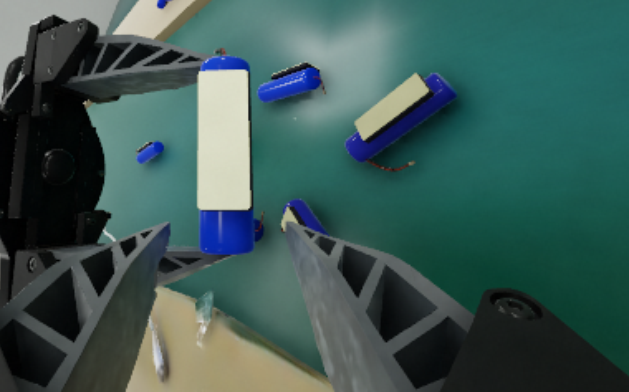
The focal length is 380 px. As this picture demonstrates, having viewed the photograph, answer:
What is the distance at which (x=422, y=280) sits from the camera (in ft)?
0.268

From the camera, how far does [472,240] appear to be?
0.665 feet

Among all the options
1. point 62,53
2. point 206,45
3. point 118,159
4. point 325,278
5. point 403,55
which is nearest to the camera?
point 325,278

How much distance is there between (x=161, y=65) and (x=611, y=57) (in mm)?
182

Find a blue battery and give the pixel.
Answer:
(220, 234)

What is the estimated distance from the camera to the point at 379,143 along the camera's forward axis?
0.767 feet

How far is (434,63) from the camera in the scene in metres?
0.238

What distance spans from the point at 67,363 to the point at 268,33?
1.277 feet

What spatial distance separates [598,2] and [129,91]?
0.209 m

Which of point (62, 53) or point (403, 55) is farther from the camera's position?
point (403, 55)

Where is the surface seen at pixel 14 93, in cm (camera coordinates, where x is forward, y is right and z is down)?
(12.1, -12.2, -4.0)

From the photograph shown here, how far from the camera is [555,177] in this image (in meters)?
0.188

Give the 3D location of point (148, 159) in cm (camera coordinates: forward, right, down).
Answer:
(51.9, -25.7, -5.5)

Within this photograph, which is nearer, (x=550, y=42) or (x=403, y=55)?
(x=550, y=42)

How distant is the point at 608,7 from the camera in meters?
0.188

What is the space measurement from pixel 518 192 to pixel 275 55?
0.251m

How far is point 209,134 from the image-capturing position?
0.360 feet

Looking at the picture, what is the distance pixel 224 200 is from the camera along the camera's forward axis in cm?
11.0
